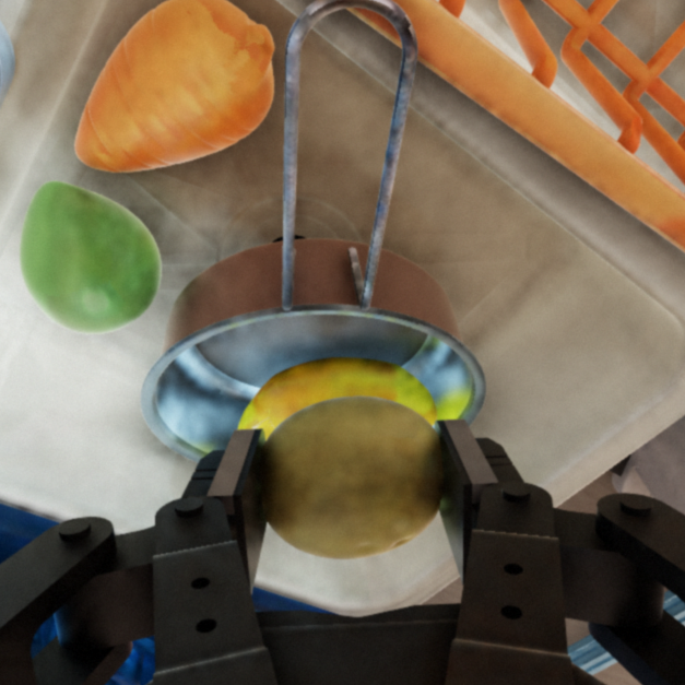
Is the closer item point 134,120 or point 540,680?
point 540,680

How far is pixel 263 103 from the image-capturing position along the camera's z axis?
5.98 inches

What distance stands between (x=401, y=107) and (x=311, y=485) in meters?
0.077

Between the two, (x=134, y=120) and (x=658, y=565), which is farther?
(x=134, y=120)

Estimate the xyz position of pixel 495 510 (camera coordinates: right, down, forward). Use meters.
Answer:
(0.026, 0.028, 0.109)

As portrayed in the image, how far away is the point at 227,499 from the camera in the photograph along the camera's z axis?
4.78 inches

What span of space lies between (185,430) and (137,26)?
0.114 metres

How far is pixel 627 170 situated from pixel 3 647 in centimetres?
12.3

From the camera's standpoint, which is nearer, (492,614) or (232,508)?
(492,614)

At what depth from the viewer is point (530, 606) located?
0.253ft

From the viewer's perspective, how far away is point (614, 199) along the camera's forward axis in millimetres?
121

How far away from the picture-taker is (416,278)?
17.4cm

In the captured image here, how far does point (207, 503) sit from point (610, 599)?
0.071 metres

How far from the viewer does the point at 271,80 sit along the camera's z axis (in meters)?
0.154

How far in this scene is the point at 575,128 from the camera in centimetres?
11.1

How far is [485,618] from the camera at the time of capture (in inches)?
2.97

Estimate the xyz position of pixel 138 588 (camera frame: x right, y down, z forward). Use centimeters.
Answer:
(-3.4, 4.1, 10.8)
